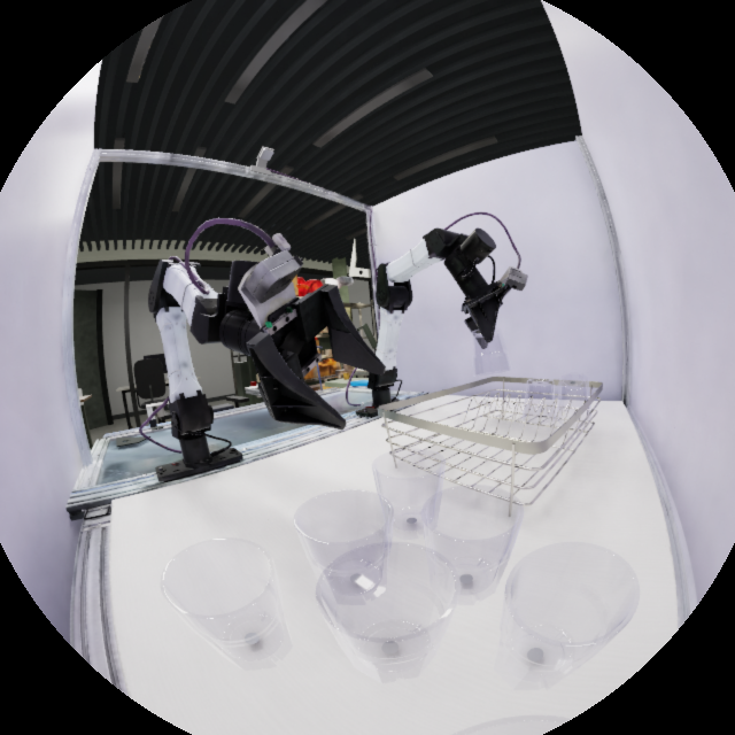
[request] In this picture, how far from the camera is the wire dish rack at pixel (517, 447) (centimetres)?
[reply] 26.0 centimeters or so.
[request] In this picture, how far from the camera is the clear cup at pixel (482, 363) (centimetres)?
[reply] 51.0 centimeters or so.
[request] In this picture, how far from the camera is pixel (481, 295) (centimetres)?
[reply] 49.5 centimeters or so.
